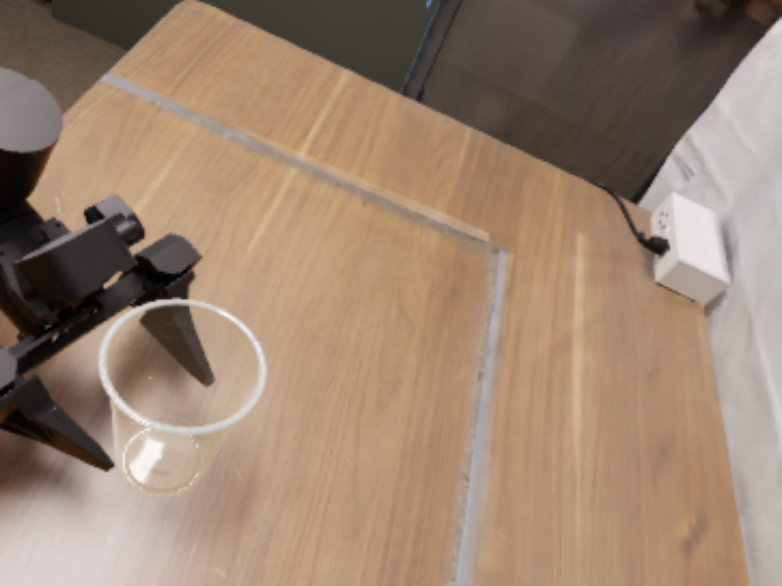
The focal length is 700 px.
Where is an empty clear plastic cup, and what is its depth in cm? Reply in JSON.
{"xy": [203, 354], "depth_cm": 46.6}
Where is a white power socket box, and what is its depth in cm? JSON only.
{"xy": [675, 227], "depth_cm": 85.7}
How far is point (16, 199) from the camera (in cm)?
41.1
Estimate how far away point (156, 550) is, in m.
0.46
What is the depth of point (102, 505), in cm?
46.6
